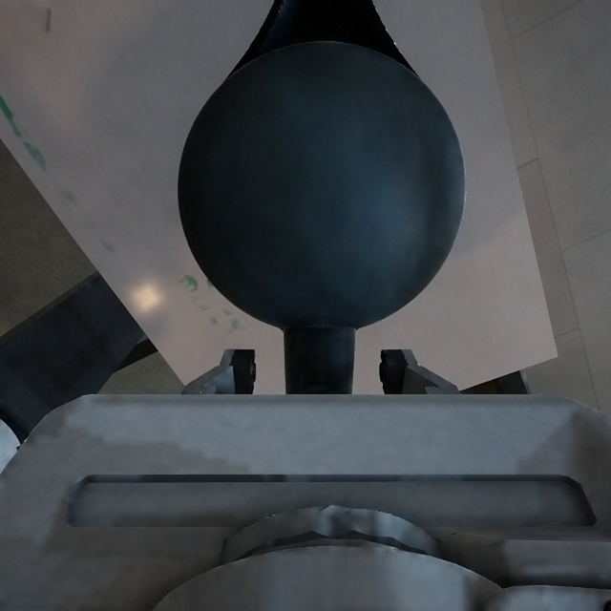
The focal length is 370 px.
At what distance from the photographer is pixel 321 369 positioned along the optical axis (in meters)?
0.170

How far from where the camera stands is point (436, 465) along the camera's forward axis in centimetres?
11.2

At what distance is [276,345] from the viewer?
0.417 metres

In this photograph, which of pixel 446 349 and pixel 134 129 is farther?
pixel 446 349

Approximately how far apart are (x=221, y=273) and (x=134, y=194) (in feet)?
0.825

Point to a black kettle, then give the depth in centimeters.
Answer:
[324, 200], 12.9 centimeters

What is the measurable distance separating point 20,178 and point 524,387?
1609 mm

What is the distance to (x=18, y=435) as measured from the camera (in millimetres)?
466

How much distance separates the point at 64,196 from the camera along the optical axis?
0.348 m

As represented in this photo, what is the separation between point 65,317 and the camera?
59.8 centimetres

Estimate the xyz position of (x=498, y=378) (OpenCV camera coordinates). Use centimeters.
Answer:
(62.1, 23.5, 120.4)

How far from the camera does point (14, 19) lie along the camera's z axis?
29.1 centimetres

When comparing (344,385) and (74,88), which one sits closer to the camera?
(344,385)

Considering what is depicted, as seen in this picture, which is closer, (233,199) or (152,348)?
(233,199)

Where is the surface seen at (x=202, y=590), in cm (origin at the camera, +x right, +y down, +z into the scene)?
(-1.8, 5.0, 6.5)

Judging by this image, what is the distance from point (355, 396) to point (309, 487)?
0.042 meters

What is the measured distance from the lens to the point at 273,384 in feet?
1.443

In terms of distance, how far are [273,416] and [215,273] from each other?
0.061 metres
